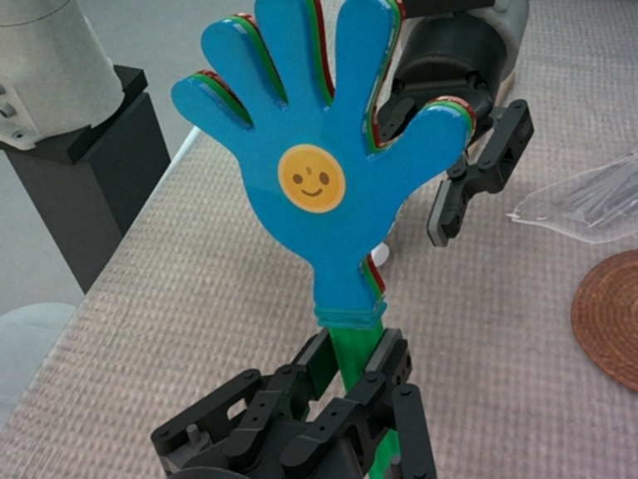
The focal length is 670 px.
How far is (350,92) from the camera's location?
268 millimetres

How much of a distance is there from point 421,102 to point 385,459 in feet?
0.788

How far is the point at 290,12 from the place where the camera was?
0.859 feet

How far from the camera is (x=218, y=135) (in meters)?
0.304

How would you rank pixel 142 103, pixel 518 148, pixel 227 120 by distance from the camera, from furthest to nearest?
1. pixel 142 103
2. pixel 518 148
3. pixel 227 120

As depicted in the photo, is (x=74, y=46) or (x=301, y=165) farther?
(x=74, y=46)

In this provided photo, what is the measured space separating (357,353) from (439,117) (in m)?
0.135

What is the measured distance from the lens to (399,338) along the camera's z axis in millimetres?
336

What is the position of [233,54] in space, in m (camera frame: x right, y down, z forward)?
(-0.036, -0.077, 0.281)

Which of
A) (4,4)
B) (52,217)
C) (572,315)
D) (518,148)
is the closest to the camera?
(518,148)

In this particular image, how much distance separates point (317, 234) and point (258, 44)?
86 millimetres

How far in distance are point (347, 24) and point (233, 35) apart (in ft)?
0.168

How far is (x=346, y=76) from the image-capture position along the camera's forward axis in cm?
26.5

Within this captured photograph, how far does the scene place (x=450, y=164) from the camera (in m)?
0.264

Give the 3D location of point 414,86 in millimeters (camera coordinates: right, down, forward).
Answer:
(67, -108, 479)

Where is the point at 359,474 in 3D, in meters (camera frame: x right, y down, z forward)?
(0.015, 0.089, 0.255)

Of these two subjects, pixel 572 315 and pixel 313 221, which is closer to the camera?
pixel 313 221

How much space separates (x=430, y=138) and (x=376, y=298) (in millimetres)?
90

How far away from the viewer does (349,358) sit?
0.343 metres

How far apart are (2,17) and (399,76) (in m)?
0.473

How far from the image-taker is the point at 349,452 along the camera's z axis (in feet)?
0.868

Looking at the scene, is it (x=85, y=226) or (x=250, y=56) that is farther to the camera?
(x=85, y=226)

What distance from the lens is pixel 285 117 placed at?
28.5cm
